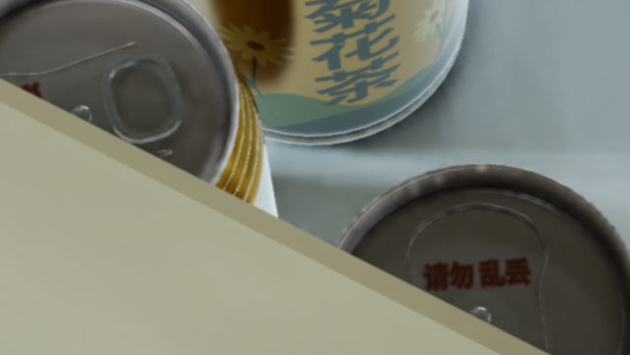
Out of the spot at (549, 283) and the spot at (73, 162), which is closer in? the spot at (73, 162)
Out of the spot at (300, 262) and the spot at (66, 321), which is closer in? the spot at (300, 262)
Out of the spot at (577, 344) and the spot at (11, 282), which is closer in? the spot at (11, 282)
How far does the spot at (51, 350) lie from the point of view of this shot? approx. 57.3 cm
